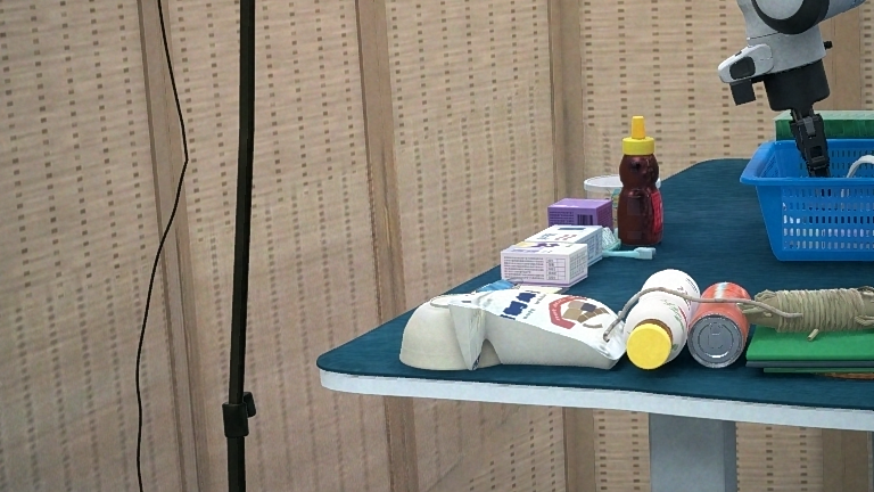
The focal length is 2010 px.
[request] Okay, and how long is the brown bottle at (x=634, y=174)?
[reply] Roughly 0.11 m
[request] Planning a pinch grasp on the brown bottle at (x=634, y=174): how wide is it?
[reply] Roughly 0.06 m
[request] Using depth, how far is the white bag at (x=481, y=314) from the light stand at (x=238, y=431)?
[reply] Roughly 0.58 m
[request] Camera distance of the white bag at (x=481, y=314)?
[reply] Roughly 1.95 m
